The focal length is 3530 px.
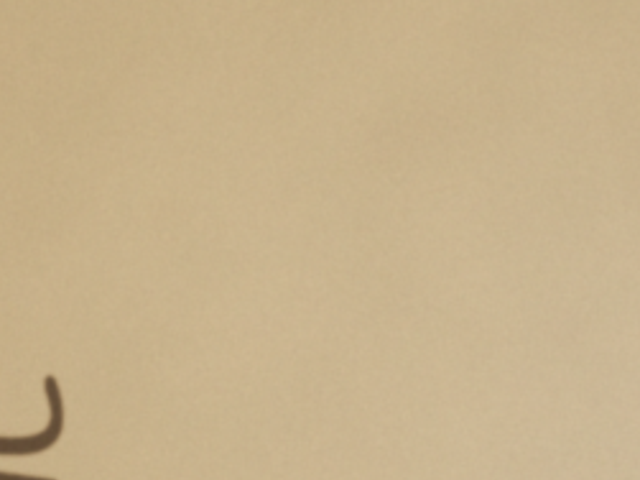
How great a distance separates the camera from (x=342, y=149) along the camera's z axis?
1.753 feet

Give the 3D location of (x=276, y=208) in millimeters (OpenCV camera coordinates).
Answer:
(-7, -5, 531)

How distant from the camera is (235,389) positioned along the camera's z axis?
0.521 m

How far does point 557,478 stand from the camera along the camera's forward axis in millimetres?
518

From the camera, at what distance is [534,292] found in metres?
0.528

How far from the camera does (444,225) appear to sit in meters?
0.531

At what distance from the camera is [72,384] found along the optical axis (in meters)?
0.521

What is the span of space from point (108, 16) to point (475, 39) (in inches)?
2.21

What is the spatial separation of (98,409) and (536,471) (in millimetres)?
65

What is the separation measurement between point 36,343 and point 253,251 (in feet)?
0.116

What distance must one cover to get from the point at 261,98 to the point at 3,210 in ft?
0.140

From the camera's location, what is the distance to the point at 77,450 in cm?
51.7

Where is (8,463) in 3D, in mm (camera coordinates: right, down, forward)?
(-46, 33, 516)

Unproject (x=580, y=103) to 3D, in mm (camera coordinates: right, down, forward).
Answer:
(40, -21, 538)

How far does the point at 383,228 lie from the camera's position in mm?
530

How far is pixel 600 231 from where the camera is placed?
1.743 ft
